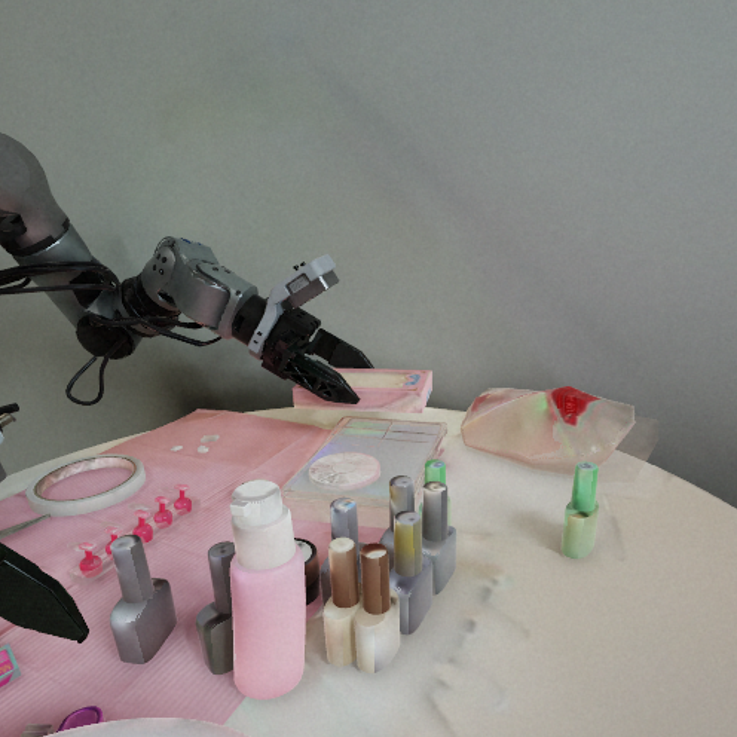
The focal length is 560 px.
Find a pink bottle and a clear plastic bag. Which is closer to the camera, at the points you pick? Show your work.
Pink bottle: pixel (277, 614), depth ≈ 26.8 cm
Clear plastic bag: pixel (528, 425), depth ≈ 51.7 cm
Comparison: 26.8 < 51.7
Closer: pink bottle
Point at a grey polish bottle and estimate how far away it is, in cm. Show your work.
Location: (132, 645)
Edge pixels: (111, 631), (176, 613)
Apparent size = √((176 − 111)² + (631 − 613)²) = 67 px
Real size ≈ 4.0 cm
Depth = focal length × real size ÷ apparent size = 560 × 4.0 ÷ 67 = 33.4 cm
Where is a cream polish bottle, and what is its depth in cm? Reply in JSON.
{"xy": [384, 644], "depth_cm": 29.9}
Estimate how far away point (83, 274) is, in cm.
59.9
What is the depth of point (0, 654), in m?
0.32
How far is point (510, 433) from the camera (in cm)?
52.8
